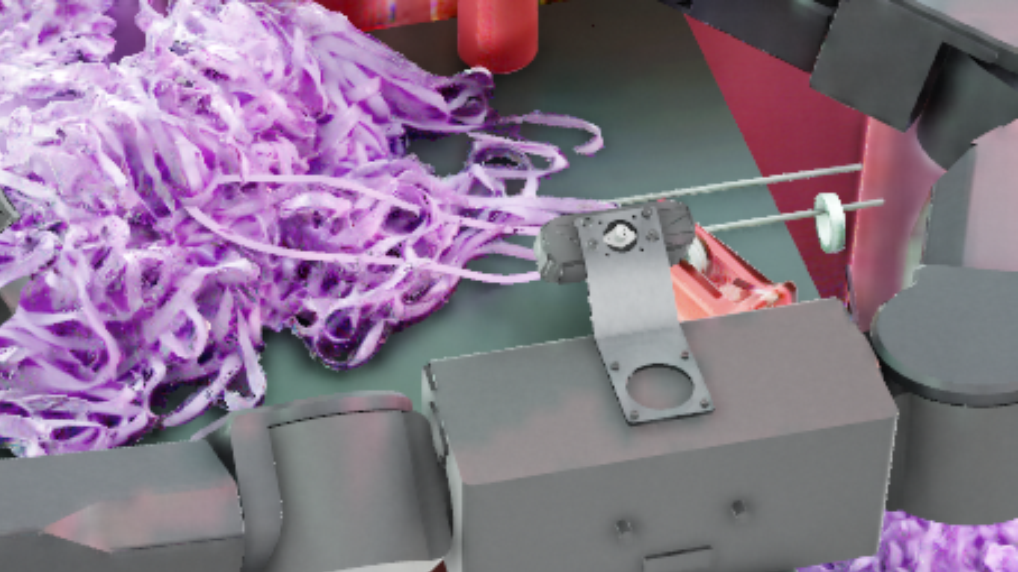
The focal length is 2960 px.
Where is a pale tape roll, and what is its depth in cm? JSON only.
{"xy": [833, 236], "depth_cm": 228.3}
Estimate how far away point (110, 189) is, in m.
2.185
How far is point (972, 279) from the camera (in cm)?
181.3
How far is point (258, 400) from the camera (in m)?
2.165
